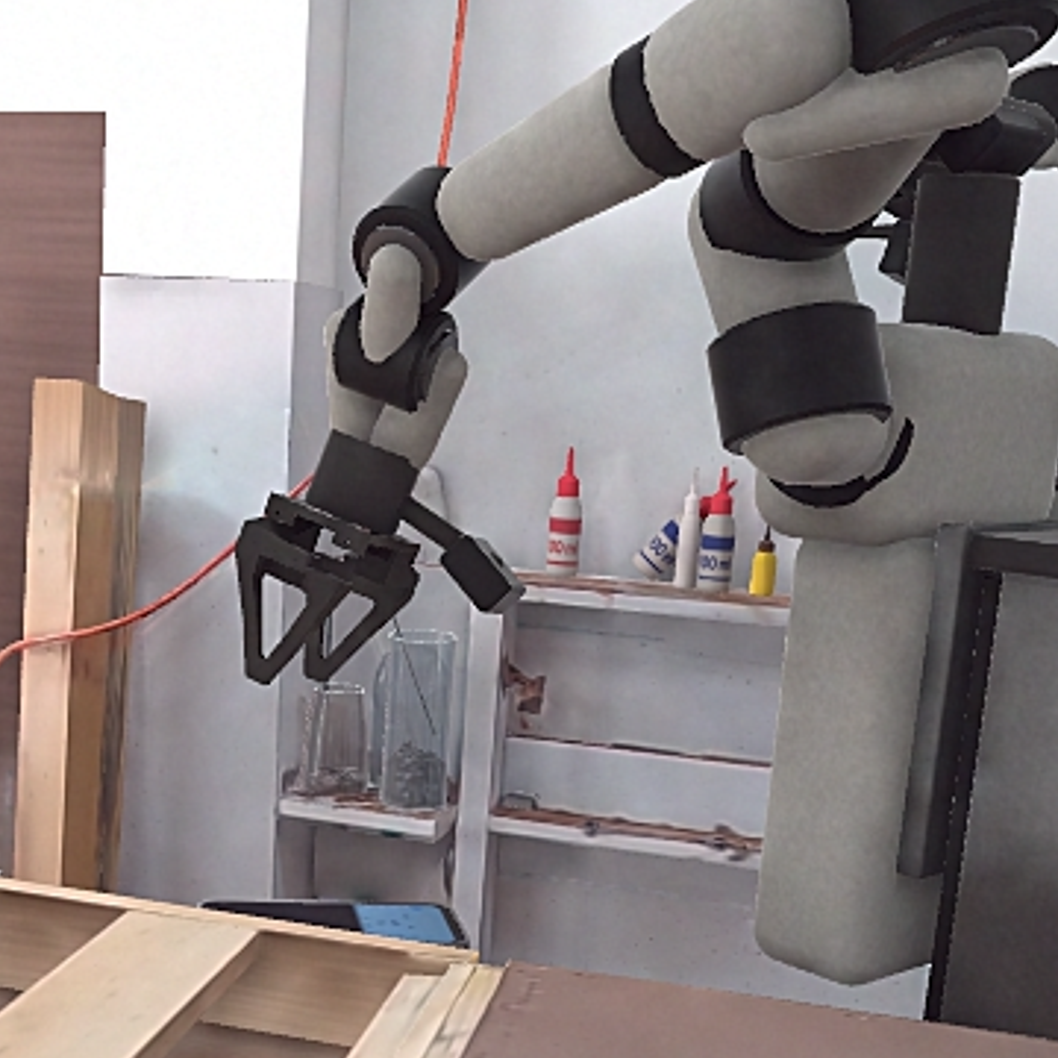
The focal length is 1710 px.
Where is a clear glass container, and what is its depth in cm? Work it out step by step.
Pixel: (412, 706)
Edges: (412, 810), (423, 629)
Size in the image = √((423 - 412)² + (810 - 629)²) = 181 px
Actual size ≈ 22.1 cm
Distance = focal length × actual size / size in the image = 1710 × 22.1 / 181 = 208.8 cm
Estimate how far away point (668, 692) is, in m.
2.035
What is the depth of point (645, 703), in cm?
204.6
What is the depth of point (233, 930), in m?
0.923
